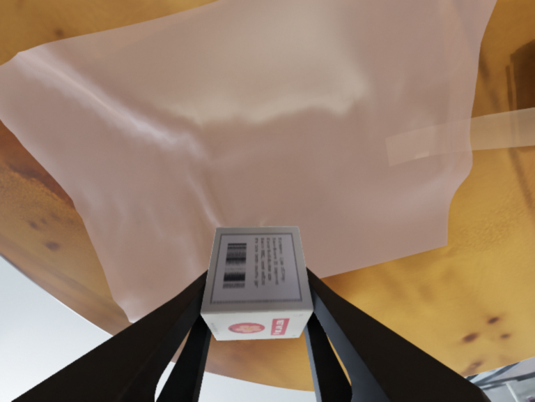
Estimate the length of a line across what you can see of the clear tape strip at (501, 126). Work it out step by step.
Real size ≈ 1.8 cm
Opposite edges: (500, 113), (503, 147)
Size in the image = √((503 - 500)² + (147 - 113)²) = 34 px
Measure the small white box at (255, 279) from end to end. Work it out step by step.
Real size ≈ 5.6 cm
Opposite edges: (255, 226), (257, 339)
Size in the image = √((257 - 255)² + (339 - 226)²) = 113 px
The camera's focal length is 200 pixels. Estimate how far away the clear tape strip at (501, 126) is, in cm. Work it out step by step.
Depth = focal length × real size / size in the image = 200 × 1.8 / 34 = 10.6 cm
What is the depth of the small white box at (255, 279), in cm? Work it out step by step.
Depth = focal length × real size / size in the image = 200 × 5.6 / 113 = 9.9 cm
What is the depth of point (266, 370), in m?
0.214
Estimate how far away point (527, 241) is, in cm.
16.1
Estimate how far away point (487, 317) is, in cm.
19.3
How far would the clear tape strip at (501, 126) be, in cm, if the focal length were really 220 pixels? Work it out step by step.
Depth = focal length × real size / size in the image = 220 × 1.8 / 34 = 11.6 cm
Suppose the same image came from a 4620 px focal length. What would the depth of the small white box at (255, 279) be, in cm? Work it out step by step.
Depth = focal length × real size / size in the image = 4620 × 5.6 / 113 = 229.0 cm
